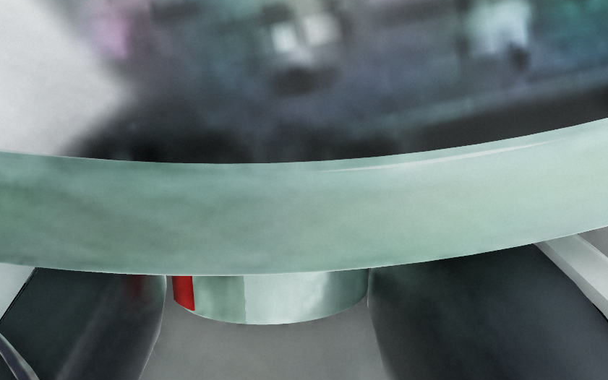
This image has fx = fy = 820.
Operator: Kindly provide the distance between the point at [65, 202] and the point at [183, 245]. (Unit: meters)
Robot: 0.010 meters.
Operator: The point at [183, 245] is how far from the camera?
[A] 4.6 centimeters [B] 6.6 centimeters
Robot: B
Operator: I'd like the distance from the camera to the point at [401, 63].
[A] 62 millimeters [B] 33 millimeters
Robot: A
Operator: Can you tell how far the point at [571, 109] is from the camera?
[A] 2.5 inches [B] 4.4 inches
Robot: A
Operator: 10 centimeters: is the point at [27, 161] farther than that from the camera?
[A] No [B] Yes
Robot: A
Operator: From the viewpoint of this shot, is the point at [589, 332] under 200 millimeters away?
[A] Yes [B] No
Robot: A
